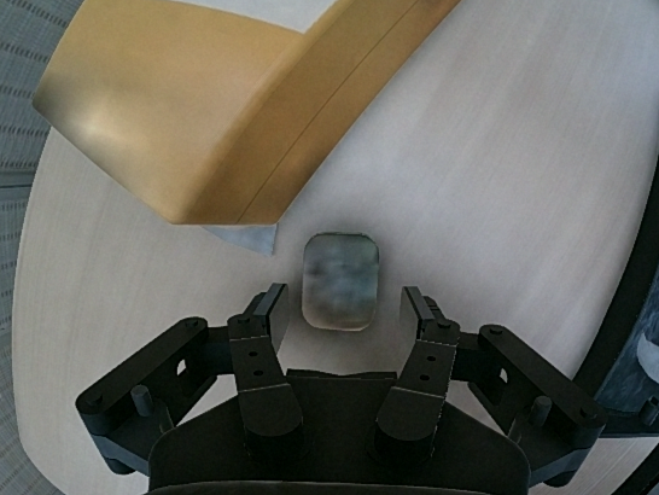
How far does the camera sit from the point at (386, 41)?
Roughly 126 mm.
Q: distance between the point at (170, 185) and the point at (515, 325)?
202 mm or so.
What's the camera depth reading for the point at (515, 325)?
Its depth is about 179 mm.
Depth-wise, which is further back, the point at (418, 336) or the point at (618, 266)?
The point at (618, 266) is farther.
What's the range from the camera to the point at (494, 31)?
It's 146 mm away.
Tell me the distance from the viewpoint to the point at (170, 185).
106 mm, roughly.
